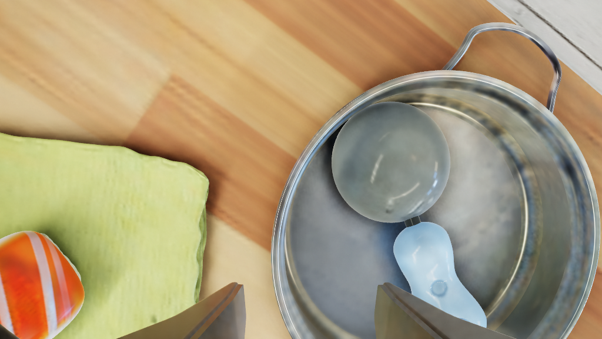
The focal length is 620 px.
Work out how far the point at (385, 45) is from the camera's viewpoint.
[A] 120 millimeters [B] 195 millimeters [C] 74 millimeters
B
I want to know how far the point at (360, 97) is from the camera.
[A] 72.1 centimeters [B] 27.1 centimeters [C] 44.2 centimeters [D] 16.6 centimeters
D
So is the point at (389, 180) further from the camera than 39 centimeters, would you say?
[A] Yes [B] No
B
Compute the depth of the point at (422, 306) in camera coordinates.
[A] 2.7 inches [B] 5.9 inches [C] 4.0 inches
C
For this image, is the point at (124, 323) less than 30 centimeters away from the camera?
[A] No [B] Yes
B
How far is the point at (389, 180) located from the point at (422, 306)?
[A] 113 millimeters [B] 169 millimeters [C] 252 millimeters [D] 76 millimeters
D
